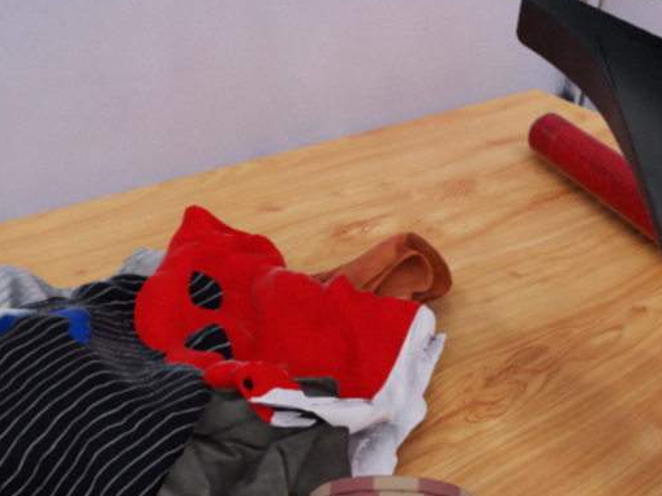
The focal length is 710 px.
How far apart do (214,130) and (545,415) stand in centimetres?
37.2

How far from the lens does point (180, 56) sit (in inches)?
22.20

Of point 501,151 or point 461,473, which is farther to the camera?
point 501,151

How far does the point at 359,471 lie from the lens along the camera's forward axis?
31.5 cm

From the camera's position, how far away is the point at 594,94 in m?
0.222

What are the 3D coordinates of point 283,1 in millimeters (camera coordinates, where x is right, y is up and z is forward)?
(-39, 202, 590)

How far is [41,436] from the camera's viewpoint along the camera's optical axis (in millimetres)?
269

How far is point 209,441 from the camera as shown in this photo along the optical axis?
0.945ft

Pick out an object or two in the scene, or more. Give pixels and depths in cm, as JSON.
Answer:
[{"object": "red garment", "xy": [257, 324], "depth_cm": 39.4}]

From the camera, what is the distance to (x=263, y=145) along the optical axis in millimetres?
643

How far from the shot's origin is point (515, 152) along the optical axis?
25.71 inches

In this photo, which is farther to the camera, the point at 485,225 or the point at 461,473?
the point at 485,225

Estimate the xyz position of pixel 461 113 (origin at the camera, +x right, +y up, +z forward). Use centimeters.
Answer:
(13.7, 14.0, 73.6)

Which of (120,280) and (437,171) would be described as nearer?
(120,280)

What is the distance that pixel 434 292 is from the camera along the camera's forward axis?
0.408m

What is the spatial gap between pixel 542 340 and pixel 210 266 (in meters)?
0.203

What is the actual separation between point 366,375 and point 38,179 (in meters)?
0.327

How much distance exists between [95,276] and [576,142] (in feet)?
1.278
